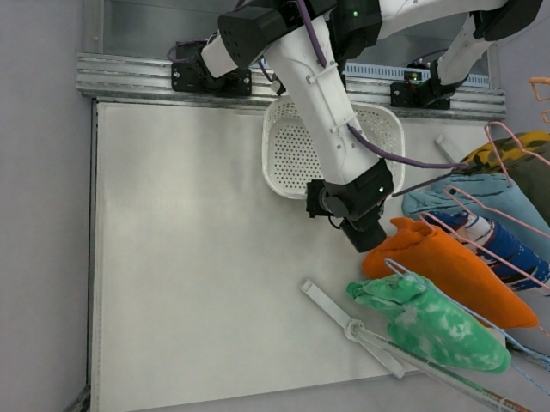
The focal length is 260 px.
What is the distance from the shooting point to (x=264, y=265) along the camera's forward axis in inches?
26.29

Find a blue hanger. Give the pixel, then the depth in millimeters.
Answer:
(543, 359), 347 millimeters

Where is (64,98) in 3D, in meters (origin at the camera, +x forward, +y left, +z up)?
(0.570, 0.460, 0.235)

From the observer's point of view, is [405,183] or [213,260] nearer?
[213,260]

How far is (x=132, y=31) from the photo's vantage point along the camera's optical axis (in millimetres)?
647

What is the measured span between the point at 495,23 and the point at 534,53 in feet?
1.888

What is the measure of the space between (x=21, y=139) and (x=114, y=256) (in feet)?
0.943

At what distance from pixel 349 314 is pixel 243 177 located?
1.514ft

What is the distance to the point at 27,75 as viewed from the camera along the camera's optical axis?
1.523 ft

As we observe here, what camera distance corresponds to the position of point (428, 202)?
68.4cm

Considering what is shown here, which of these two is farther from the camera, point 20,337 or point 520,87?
point 520,87

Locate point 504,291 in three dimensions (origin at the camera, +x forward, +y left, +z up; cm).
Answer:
(47.9, -42.0, -15.7)

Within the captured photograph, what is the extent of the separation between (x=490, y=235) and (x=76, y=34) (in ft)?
3.317

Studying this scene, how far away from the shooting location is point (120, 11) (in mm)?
644

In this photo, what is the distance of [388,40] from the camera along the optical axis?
0.776m

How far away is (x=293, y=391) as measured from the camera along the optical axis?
653mm

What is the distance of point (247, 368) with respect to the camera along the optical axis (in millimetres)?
643

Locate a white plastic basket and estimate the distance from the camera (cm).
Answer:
(289,120), 68.9 cm

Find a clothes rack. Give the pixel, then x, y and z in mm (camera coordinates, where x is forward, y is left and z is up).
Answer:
(357,334), at (647, -204, -319)
